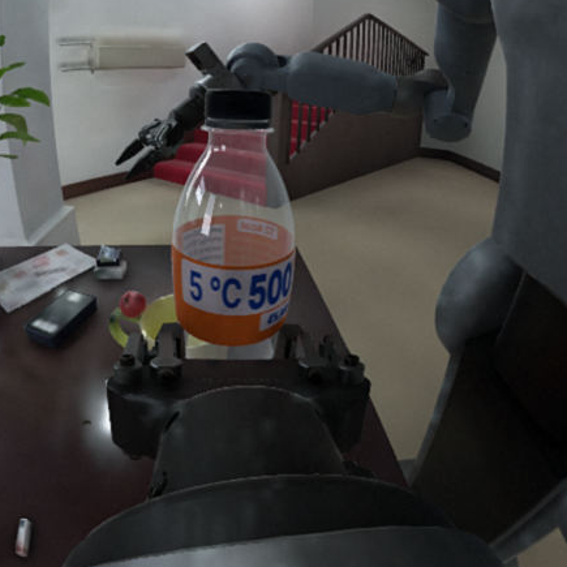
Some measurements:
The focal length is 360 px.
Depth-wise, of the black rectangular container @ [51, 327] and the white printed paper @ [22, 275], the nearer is the black rectangular container.
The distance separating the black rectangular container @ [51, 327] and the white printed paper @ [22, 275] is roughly 0.222 meters.
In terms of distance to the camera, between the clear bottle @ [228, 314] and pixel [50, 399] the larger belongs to pixel [50, 399].
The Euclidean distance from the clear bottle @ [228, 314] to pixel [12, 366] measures 0.386 meters.
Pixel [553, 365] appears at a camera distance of 0.192 meters.
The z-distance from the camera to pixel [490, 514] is 0.248 meters.
